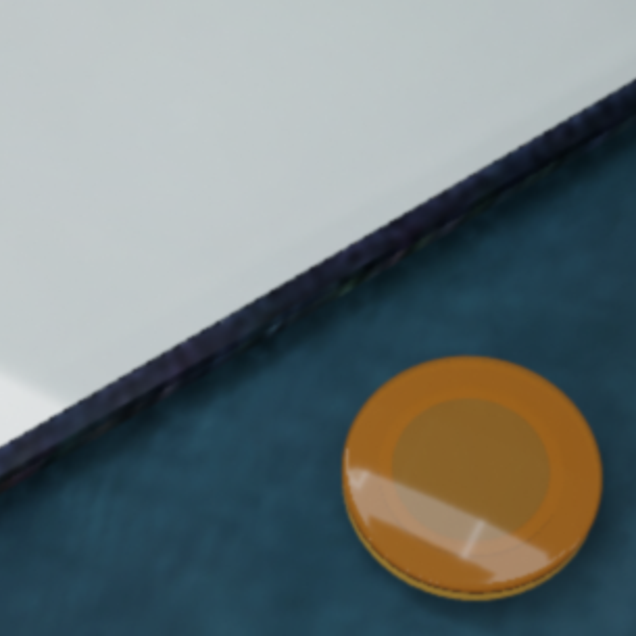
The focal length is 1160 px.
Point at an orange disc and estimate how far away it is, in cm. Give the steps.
Pixel: (426, 482)
Edges: (342, 478), (602, 478)
Size in pixels = 602 - 342 = 260 px
Physical size ≈ 3.0 cm
Distance = focal length * physical size / size in pixels = 1160 * 3.0 / 260 = 13.4 cm
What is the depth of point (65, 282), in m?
0.16
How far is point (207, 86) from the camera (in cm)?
17.1
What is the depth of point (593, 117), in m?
0.16
